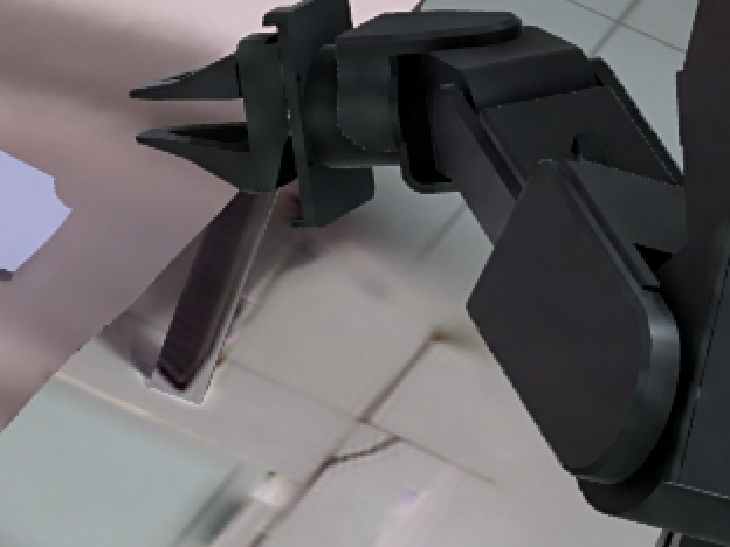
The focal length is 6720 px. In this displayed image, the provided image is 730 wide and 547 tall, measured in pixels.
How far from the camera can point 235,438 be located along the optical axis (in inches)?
170.49

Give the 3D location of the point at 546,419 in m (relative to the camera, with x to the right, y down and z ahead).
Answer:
(0.075, 0.061, 2.793)

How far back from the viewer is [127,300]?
130.58 inches

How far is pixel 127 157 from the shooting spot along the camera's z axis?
11.350ft

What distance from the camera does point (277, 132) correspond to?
10.098 ft

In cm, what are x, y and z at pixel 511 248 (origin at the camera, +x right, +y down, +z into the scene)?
(6.2, -1.0, 285.6)

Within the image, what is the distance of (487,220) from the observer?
295.7 cm

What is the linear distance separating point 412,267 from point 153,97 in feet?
5.021

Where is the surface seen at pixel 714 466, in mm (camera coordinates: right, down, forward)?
(143, 79, 2740)

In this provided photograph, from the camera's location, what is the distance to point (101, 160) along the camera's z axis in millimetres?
3447

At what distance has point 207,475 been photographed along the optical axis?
4272 mm

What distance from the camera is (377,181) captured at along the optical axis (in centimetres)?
474.7

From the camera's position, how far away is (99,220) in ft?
11.103
